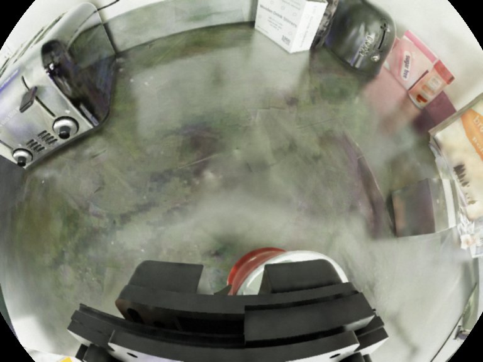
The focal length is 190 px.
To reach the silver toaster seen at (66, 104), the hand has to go left.
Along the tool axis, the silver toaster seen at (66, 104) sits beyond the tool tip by 10 centimeters.
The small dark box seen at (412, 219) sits 29 centimeters from the gripper's fingertips.
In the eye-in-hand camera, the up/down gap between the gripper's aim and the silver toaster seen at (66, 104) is 18 centimeters up.
